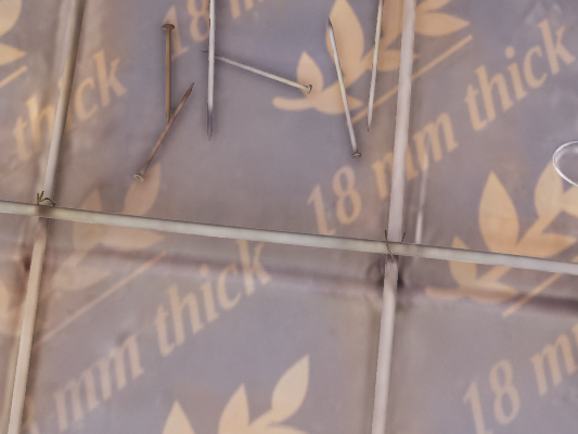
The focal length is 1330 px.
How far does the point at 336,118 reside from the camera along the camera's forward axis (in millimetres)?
976

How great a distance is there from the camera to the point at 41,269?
3.096 feet

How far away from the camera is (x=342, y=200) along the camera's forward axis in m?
0.960

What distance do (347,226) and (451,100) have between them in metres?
0.122

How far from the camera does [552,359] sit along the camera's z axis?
0.925 m

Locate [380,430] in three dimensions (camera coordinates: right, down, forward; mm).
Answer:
(62, 145, 904)

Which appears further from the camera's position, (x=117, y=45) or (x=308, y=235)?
(x=117, y=45)

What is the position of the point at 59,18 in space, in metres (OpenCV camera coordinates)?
(-0.173, -0.149, 1.003)

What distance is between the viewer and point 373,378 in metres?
0.926

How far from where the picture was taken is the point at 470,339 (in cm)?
93.1

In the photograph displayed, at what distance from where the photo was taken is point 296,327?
0.937 meters

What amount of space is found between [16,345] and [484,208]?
1.135ft

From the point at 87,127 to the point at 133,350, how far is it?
17.0cm

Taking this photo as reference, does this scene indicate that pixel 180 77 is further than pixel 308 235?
Yes

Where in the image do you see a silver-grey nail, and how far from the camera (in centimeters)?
[210,55], 98.4 centimeters

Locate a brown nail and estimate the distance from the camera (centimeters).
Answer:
[168,100], 97.9 centimeters

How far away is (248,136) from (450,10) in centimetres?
17.9

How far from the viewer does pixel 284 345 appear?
0.934 meters
